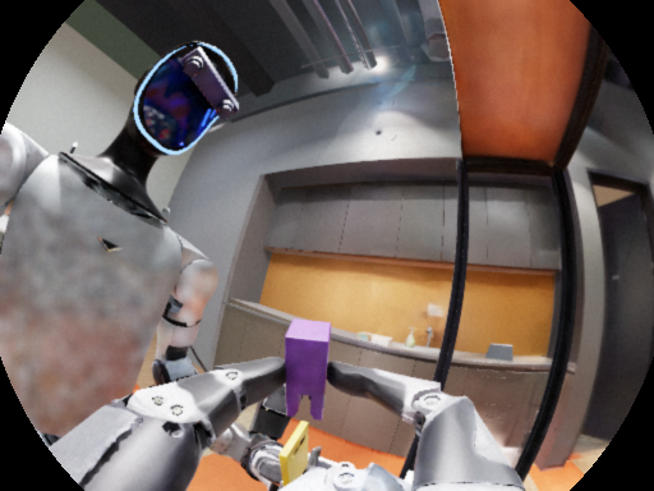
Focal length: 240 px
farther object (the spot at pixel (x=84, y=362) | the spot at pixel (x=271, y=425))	The spot at pixel (x=271, y=425).
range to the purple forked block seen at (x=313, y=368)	7.5 cm.
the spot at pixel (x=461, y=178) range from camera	52.9 cm.
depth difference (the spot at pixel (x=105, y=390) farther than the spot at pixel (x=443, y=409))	9.7 cm.
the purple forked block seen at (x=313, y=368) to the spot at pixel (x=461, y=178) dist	61.3 cm.
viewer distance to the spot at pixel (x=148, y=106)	14.6 cm.
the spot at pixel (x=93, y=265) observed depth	12.8 cm.
